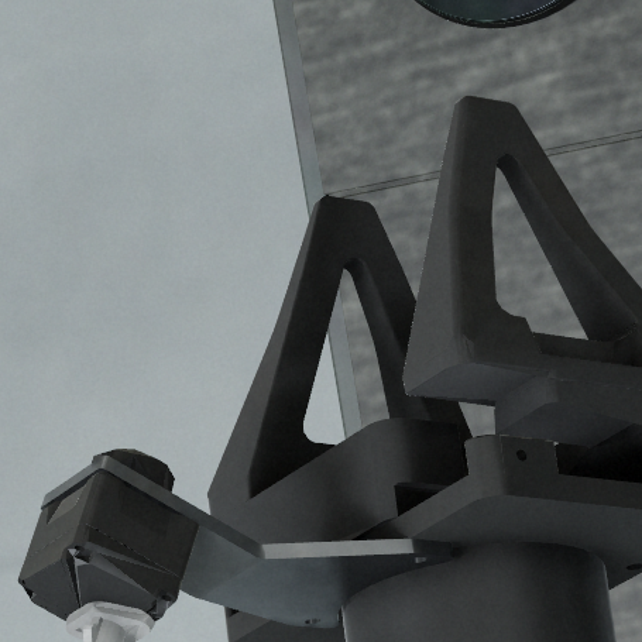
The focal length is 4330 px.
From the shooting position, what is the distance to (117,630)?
863 mm

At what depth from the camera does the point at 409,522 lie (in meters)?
0.885

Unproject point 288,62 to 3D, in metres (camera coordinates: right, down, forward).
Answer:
(-0.010, -0.076, 1.279)

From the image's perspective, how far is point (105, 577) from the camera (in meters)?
0.856

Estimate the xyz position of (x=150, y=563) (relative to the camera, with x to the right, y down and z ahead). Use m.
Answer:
(-0.034, 0.048, 0.859)

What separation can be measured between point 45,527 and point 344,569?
6.3 cm

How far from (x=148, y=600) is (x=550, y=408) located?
0.309ft

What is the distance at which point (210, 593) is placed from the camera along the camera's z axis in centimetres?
89.2

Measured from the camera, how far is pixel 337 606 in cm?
91.0

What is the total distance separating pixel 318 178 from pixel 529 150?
34.8 cm

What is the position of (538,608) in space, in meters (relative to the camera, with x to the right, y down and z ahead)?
(0.045, 0.059, 0.891)

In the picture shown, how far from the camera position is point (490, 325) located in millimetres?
885

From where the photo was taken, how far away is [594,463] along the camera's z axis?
3.007 feet

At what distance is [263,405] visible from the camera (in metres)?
0.946

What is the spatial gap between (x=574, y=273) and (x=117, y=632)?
13.3 cm

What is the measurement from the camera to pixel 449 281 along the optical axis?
89.3 cm
